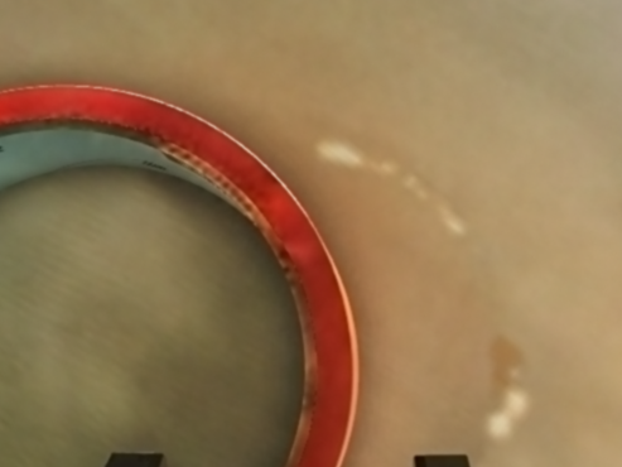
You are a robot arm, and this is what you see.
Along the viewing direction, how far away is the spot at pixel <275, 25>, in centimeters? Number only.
20.1
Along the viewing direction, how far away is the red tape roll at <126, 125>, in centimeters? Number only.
17.3
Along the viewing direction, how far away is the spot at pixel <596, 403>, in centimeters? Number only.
18.7
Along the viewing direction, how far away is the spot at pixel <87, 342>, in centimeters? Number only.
19.3
